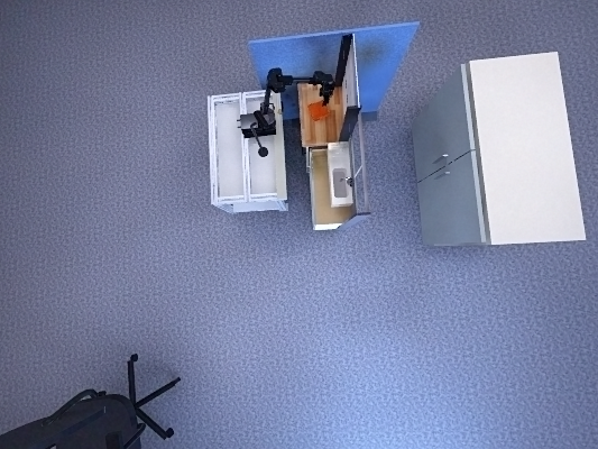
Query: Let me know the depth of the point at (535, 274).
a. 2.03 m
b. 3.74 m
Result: a
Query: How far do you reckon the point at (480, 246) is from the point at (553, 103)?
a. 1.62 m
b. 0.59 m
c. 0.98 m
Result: c
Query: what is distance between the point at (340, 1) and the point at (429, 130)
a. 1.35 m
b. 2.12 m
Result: a
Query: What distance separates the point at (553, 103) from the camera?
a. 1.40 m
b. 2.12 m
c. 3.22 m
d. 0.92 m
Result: a
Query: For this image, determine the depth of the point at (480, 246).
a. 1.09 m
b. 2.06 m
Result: b
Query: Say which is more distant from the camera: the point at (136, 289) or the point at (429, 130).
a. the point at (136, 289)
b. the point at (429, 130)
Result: a
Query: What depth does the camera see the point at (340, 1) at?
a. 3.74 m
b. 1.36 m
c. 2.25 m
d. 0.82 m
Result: c
